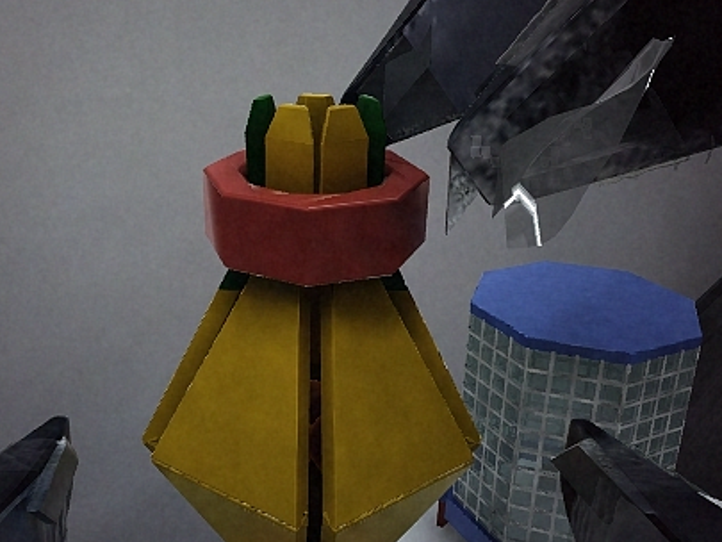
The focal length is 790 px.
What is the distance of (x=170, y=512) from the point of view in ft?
2.31

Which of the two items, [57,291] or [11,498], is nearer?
[11,498]

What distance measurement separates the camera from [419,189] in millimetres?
98

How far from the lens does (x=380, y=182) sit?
10.1 centimetres

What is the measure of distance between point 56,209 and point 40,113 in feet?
0.22

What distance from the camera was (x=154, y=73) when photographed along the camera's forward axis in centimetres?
57.1

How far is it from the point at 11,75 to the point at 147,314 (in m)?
0.22

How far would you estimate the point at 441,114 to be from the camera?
126 millimetres

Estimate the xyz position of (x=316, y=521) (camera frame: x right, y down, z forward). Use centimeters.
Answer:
(-0.7, 3.7, 11.6)

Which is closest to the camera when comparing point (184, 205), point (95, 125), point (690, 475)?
point (95, 125)

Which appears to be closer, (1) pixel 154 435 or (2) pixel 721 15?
(2) pixel 721 15

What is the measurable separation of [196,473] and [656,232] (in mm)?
1719

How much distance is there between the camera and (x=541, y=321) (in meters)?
0.25

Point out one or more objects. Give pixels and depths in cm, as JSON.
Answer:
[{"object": "ring", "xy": [303, 243], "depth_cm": 8.9}]

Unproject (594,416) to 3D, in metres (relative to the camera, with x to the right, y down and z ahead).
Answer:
(0.068, 0.043, 0.239)

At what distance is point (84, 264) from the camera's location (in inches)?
22.17

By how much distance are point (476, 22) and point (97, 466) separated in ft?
1.91

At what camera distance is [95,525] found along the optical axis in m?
0.64
